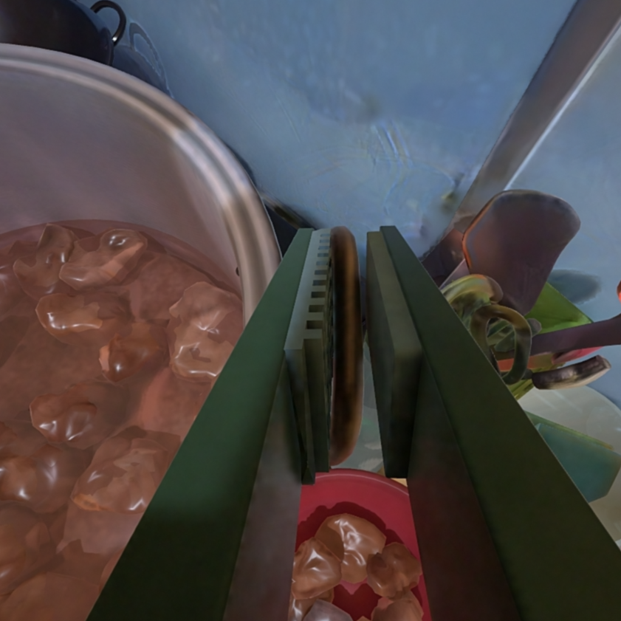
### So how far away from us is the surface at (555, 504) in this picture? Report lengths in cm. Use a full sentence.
The camera is separated from the surface at (555, 504) by 2.0 centimeters.

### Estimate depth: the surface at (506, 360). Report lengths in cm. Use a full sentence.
Along the camera's viewing axis, the surface at (506, 360) is 29.5 centimeters out.

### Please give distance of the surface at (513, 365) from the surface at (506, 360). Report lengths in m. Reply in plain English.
Straight-line distance, the surface at (513, 365) to the surface at (506, 360): 0.084 meters.

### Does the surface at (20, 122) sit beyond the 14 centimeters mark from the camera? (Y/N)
Y

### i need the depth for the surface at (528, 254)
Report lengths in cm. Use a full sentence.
The estimated depth of the surface at (528, 254) from the camera is 21.8 centimeters.

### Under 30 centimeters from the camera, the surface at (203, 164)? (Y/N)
Y

